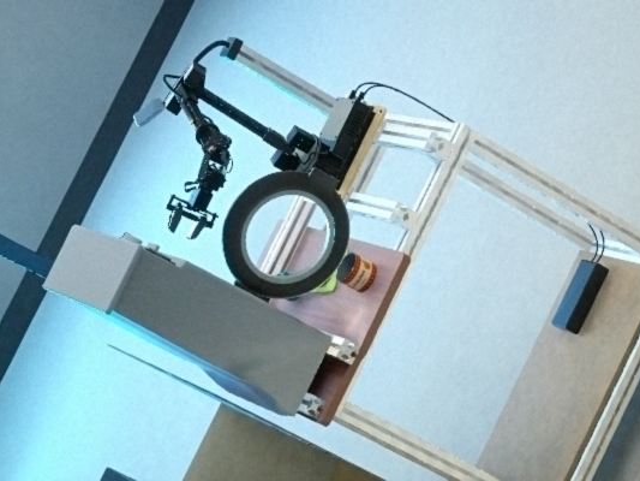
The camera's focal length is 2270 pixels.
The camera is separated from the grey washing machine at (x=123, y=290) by 420 centimeters.
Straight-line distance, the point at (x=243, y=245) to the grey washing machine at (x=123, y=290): 26 centimeters.
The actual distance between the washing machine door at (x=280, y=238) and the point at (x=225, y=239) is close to 11 centimeters.
